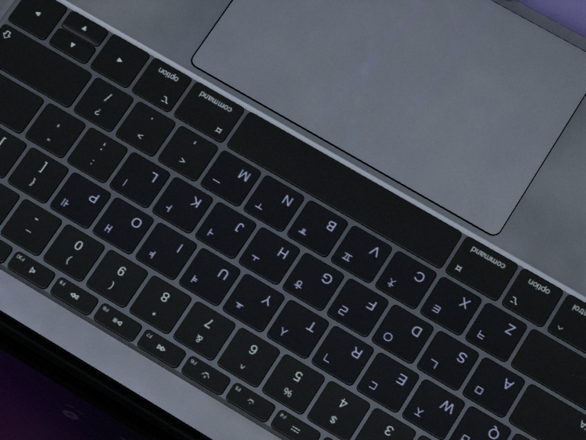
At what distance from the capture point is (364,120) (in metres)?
0.75

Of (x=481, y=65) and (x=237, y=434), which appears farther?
(x=481, y=65)

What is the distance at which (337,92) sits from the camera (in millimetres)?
755

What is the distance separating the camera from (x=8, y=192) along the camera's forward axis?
2.430 feet

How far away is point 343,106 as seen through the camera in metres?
0.75

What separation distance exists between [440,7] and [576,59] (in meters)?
0.06

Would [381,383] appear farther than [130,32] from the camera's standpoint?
No

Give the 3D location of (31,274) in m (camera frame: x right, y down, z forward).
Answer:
(-0.096, 0.020, 0.729)

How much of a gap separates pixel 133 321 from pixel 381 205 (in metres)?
0.10

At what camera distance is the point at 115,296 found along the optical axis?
726mm

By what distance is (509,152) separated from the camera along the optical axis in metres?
0.75

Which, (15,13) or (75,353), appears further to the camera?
(15,13)

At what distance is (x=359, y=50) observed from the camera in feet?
2.50

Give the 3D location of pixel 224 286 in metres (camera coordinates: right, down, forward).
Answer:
(-0.025, 0.024, 0.728)

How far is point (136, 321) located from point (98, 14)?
0.12m

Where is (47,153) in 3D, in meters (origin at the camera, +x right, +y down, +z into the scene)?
(-0.092, -0.025, 0.747)

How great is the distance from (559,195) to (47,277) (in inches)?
7.56

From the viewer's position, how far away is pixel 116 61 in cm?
76.0

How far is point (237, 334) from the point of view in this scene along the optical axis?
28.39 inches

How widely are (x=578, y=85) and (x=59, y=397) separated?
9.05 inches

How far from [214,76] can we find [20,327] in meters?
0.12
